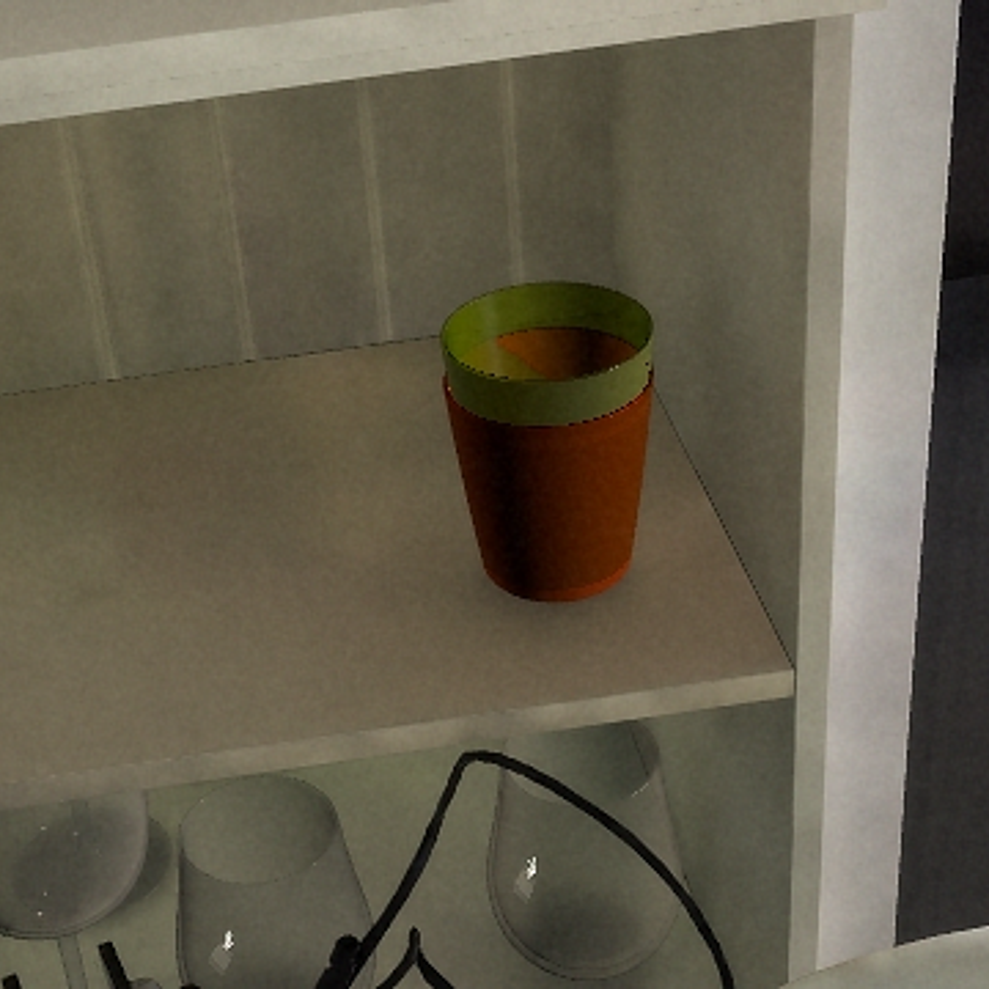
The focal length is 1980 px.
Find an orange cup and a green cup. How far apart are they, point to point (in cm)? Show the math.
Orange cup: at (539, 493), depth ≈ 70.6 cm
Green cup: at (537, 339), depth ≈ 75.1 cm
Gap across the image ≈ 5.9 cm
Depth gap = 75.1 - 70.6 = 4.5 cm
Straight-line distance = sqrt(gap across the image^2 + depth gap^2) = sqrt(5.9^2 + 4.5^2) = 7.4 cm
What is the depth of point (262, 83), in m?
0.56
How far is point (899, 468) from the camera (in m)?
1.03
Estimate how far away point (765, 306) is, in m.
0.67
